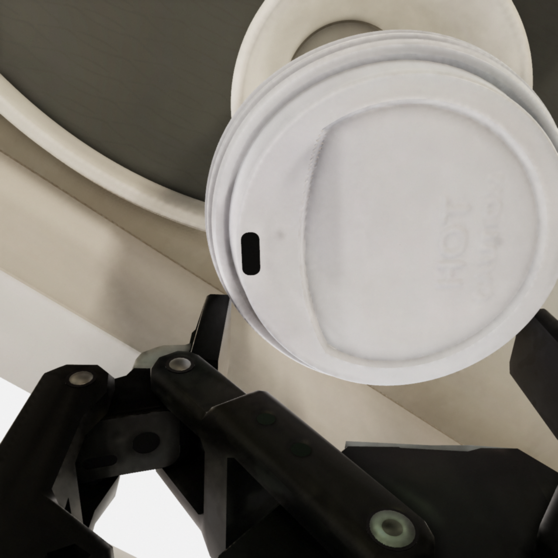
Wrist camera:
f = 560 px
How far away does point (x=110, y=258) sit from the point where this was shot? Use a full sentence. From the viewpoint of this photo, point (x=110, y=258) is 28.3 cm away.
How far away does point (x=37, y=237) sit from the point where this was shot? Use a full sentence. From the viewpoint of this photo, point (x=37, y=237) is 25.6 cm away.
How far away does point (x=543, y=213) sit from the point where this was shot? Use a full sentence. From the viewpoint of this photo, point (x=543, y=213) is 12.6 cm away.
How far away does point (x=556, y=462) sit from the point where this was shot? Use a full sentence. From the viewpoint of this photo, point (x=556, y=462) is 37.7 cm away.
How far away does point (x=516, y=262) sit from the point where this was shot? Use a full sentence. From the viewpoint of this photo, point (x=516, y=262) is 13.2 cm away.
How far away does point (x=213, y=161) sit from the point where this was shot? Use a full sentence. From the viewpoint of this photo, point (x=213, y=161) is 14.3 cm away.
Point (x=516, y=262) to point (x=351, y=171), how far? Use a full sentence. The actual distance between point (x=516, y=262) and point (x=351, y=171) is close to 4.5 cm.
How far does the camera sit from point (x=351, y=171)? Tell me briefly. The camera depth at point (x=351, y=171) is 12.5 cm.
